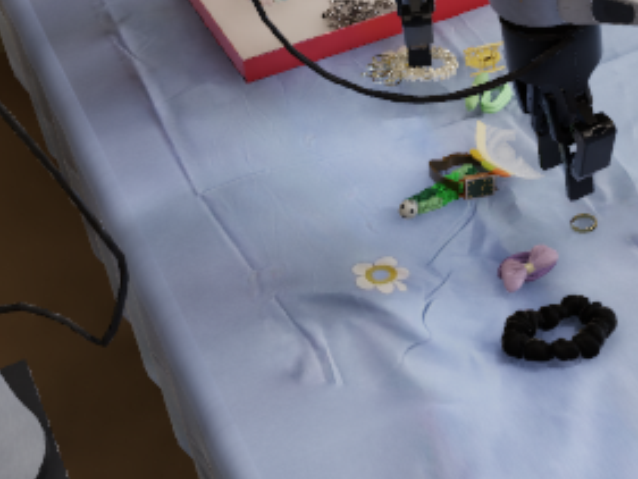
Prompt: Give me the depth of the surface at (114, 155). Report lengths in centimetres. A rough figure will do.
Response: 156

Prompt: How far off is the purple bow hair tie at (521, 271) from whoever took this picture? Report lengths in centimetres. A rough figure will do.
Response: 134

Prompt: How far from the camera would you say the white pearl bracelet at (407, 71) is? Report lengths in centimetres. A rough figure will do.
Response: 154

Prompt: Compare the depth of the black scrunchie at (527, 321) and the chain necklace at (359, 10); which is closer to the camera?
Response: black scrunchie

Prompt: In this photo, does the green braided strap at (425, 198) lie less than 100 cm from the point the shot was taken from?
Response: No.

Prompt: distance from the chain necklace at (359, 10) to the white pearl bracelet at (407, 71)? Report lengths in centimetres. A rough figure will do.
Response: 17

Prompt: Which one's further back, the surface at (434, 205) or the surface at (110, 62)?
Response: surface at (110, 62)

